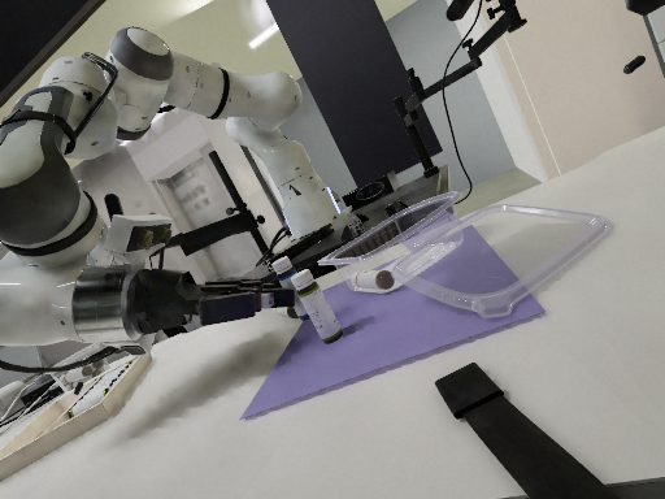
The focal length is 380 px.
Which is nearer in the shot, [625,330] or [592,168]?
[625,330]

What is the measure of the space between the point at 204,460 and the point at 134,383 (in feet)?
1.48

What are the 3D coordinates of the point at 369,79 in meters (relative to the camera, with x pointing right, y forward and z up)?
(0.203, 2.082, 0.928)

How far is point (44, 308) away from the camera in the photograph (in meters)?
0.39

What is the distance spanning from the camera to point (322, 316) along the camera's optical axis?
0.39 metres

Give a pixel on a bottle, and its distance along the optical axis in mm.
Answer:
[334, 333], 393 mm

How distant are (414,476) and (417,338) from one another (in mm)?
136

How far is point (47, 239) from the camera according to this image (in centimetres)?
40.1

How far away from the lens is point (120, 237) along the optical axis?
37.8 cm

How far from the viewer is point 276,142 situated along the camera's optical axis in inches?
38.37

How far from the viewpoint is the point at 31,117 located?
44.2 cm

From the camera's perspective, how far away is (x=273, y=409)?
322mm

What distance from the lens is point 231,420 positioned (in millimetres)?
343

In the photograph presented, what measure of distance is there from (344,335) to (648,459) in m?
0.28

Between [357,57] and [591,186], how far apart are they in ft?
6.14

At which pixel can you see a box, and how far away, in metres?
(53, 434), 0.521 metres

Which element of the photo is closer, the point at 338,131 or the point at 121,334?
the point at 121,334

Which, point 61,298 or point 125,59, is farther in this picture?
point 125,59

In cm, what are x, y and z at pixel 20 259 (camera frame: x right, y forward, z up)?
(-36.9, 44.9, -1.2)

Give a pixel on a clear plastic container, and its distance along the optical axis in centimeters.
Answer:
(431, 237), 42.8 centimeters
